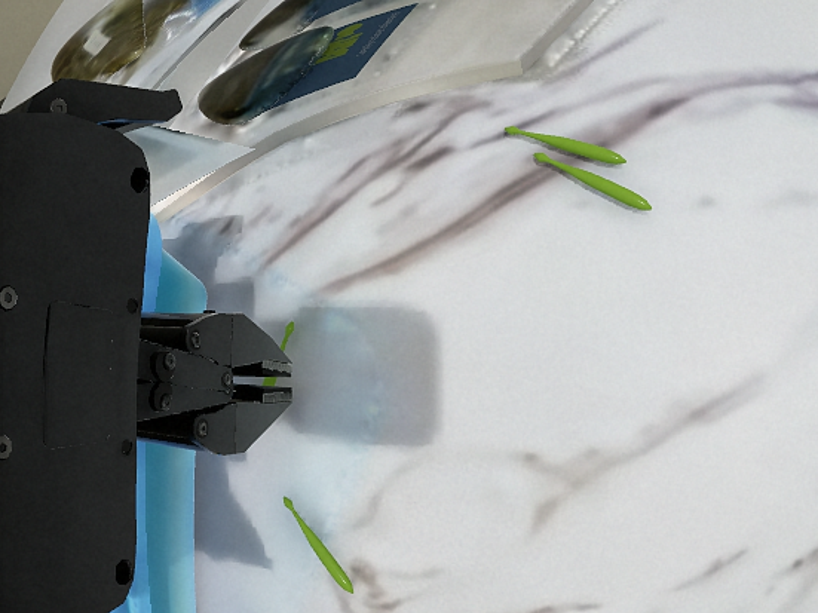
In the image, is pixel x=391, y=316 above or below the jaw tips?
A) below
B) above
B
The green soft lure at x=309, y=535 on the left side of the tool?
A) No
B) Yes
A
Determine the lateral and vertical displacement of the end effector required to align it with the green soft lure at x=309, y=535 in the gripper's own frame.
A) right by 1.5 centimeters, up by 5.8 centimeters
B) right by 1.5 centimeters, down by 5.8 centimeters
B
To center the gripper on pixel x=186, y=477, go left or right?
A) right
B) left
B
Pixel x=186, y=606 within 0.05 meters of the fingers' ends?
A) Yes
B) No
B
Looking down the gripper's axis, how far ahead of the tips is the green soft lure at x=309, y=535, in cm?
0.7 centimeters
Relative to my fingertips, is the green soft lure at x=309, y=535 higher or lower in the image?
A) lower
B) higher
A
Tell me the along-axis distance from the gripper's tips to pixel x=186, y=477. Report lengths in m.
0.007 meters
